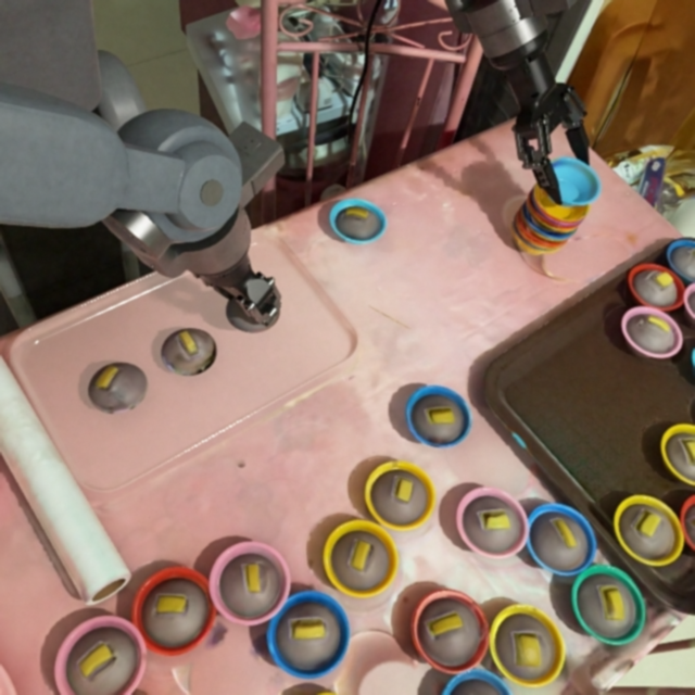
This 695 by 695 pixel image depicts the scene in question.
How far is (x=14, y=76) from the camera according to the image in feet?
2.165

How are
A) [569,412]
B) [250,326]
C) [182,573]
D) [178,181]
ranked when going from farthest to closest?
[569,412]
[250,326]
[182,573]
[178,181]

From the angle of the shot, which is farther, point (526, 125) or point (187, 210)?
point (526, 125)

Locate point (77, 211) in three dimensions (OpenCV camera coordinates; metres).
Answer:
(-0.163, -0.082, 0.419)

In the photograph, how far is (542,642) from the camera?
674 mm

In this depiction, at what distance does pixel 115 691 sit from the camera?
0.611 m

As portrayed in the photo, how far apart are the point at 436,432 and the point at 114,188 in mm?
467

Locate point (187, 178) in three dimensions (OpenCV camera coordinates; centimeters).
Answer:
(-10.8, -11.3, 46.7)

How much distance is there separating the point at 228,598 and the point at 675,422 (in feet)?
1.877

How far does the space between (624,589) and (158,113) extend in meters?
0.632

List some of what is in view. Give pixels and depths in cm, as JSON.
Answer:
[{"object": "white plastic wrap roll", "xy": [42, 490], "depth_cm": 67.2}, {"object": "red container", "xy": [455, 642], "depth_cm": 66.2}, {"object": "pink cup", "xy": [256, 546], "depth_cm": 69.1}, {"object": "cupcake", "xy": [444, 415], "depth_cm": 78.3}, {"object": "cake", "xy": [116, 658], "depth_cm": 61.7}]

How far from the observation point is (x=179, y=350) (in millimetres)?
779

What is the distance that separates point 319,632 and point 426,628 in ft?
0.341

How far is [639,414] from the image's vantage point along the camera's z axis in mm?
856

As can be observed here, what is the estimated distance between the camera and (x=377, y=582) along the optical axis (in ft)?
2.279

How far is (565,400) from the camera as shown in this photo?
85.2 cm

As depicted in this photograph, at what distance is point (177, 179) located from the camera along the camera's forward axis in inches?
18.28

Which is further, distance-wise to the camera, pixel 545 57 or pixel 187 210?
pixel 545 57
